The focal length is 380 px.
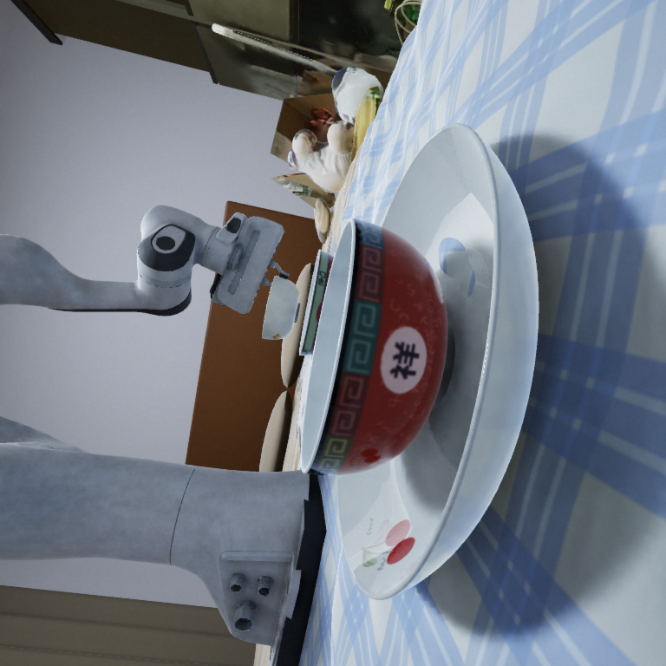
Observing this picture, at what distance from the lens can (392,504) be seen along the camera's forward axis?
18.6 centimetres

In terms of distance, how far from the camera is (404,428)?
0.442 ft

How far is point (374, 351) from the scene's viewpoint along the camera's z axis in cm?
12.1

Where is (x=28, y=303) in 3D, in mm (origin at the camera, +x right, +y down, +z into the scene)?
(-498, -49, 619)

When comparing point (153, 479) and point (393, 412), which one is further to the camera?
point (153, 479)

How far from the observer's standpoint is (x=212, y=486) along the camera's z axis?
1.452 ft

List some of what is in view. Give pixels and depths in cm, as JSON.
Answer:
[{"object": "white cherry plate", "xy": [466, 198], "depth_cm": 16.5}]

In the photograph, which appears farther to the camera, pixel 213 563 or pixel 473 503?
pixel 213 563

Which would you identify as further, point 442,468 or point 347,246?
point 347,246

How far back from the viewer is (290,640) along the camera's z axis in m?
0.405

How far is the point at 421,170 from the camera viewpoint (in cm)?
18.4

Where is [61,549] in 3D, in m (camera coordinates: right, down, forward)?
(-0.281, 0.224, 0.392)

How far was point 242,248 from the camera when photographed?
76.8cm

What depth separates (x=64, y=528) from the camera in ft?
1.266

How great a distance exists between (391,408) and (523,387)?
0.046m

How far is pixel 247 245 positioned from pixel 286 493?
19.95 inches

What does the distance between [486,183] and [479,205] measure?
0.057 ft

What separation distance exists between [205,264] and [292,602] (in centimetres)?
59.7
